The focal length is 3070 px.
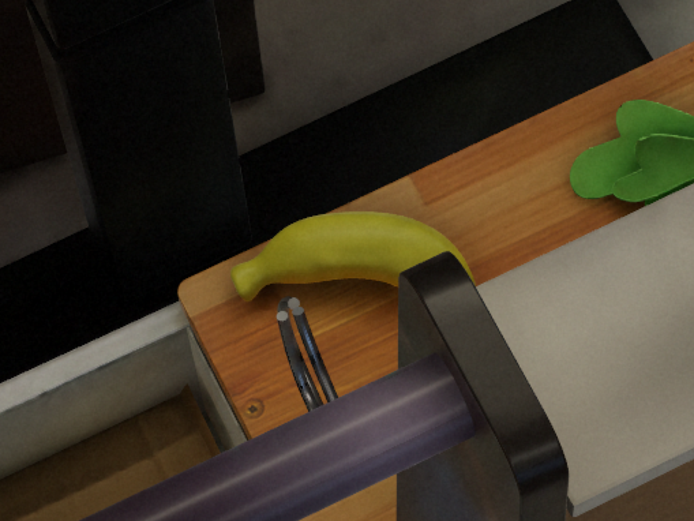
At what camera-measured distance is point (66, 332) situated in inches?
70.88

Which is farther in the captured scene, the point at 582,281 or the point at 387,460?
the point at 582,281

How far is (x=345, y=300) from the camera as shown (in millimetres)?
1223

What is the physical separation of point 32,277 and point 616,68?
37.3cm

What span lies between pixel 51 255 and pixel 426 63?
0.266 metres

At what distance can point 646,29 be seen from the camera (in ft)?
6.248

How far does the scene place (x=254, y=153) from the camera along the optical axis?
72.45 inches

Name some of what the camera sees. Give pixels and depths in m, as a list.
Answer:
- yellow toy banana (303,254): 1.200 m

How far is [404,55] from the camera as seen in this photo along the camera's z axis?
1903 mm

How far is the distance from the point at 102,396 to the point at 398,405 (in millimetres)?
594

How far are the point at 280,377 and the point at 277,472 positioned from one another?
1.783ft

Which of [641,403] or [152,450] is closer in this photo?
[641,403]

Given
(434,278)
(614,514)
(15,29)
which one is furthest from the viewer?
(15,29)

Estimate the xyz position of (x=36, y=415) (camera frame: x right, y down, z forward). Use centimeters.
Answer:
(-12.5, 6.2, 124.1)

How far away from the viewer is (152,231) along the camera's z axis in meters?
1.729

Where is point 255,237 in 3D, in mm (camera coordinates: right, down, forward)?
(-54, -13, 1819)

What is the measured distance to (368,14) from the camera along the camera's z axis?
6.281 ft

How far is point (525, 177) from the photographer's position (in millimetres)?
1241
